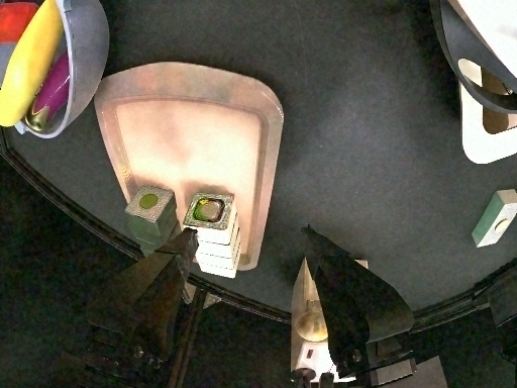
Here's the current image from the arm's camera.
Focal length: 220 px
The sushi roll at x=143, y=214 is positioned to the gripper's left.
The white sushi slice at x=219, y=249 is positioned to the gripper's left.
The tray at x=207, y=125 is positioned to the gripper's left.
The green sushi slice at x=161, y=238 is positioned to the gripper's left.
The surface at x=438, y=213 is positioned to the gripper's right.
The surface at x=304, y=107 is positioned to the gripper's right.
